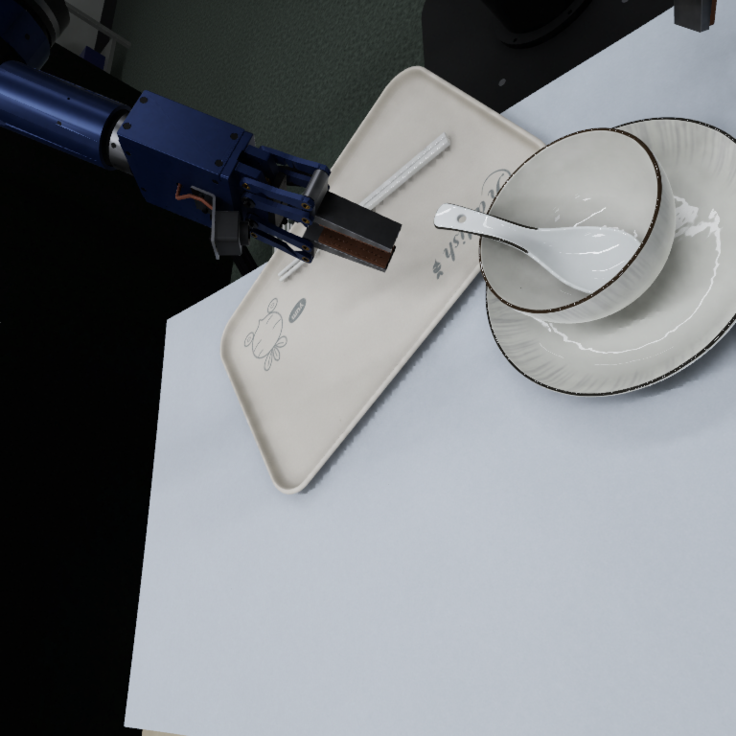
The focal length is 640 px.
the white ceramic spoon at pixel column 587, row 265 distance from lens:
40 centimeters
farther from lens, point column 654, row 565 or the white chopstick at pixel column 391, row 189:
the white chopstick at pixel column 391, row 189
depth of point column 473, row 434:
47 centimeters
camera-nearest of point column 536, row 492 and point column 88, row 195:
point column 536, row 492
